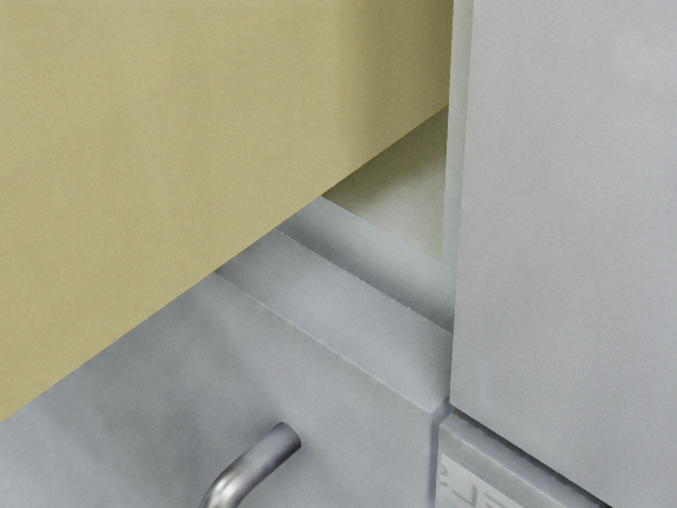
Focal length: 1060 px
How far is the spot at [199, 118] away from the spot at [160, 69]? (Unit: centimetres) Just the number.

1.2

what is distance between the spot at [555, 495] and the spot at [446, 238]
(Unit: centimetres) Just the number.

5.3

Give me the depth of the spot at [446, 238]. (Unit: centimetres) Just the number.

20.5

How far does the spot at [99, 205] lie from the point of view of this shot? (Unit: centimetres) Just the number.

15.1

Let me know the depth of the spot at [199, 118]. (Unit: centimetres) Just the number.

15.8

